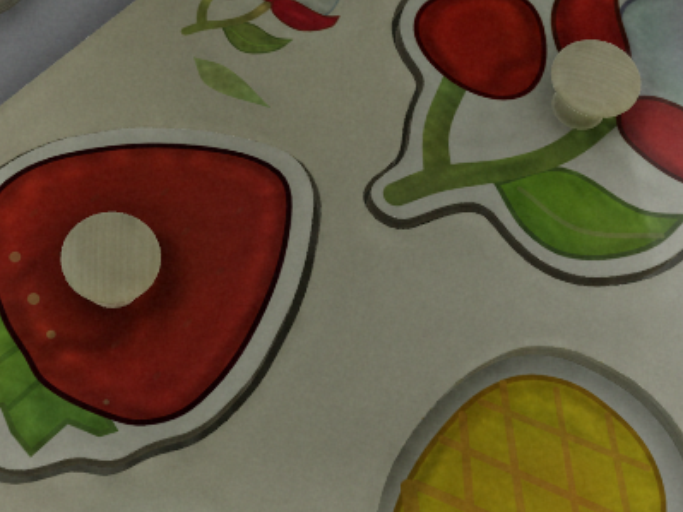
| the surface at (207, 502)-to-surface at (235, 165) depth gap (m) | 0.021 |
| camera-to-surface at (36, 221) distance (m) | 0.150 |
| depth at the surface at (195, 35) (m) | 0.167 |
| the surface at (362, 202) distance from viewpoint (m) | 0.159 |
